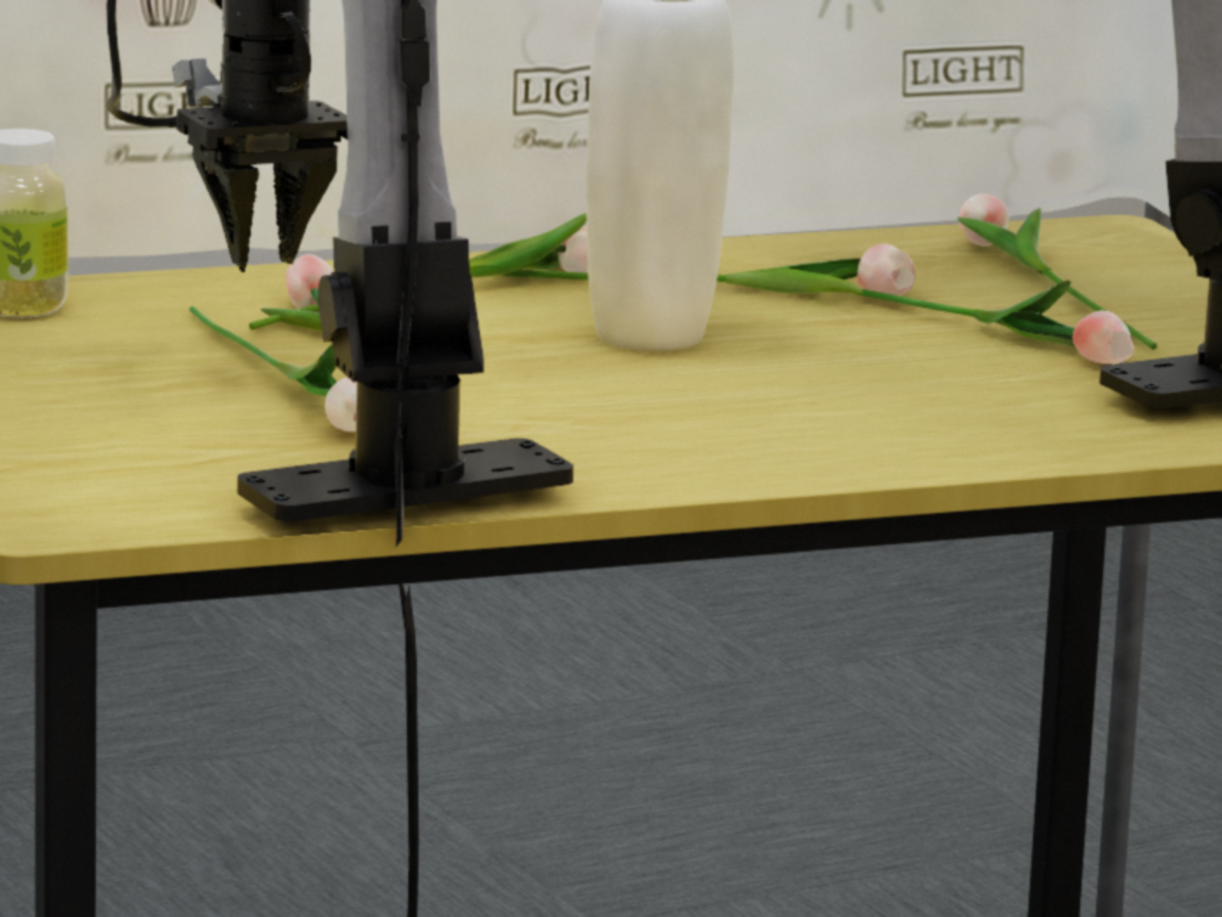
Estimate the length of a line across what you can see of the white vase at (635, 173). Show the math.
Physical size: about 9.6 cm
Opposite edges: (586, 171), (728, 177)
Size in pixels = sqrt((728 - 586)^2 + (177 - 171)^2) = 142 px
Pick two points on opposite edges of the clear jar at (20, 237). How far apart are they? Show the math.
Physical size: about 10.3 cm
Opposite edges: (20, 166), (20, 316)
Size in pixels = 316 - 166 = 150 px
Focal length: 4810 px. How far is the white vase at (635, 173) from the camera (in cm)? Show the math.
Distance from the camera = focal length * physical size / size in pixels = 4810 * 9.6 / 142 = 325.2 cm
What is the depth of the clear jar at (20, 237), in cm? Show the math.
Distance from the camera = focal length * physical size / size in pixels = 4810 * 10.3 / 150 = 330.3 cm
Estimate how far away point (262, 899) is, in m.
4.236
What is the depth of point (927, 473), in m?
3.004
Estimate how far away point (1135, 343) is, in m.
3.305
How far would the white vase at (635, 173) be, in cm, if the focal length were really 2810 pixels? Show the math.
Distance from the camera = focal length * physical size / size in pixels = 2810 * 9.6 / 142 = 190.0 cm
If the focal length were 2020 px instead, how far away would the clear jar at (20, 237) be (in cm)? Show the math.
Distance from the camera = focal length * physical size / size in pixels = 2020 * 10.3 / 150 = 138.7 cm
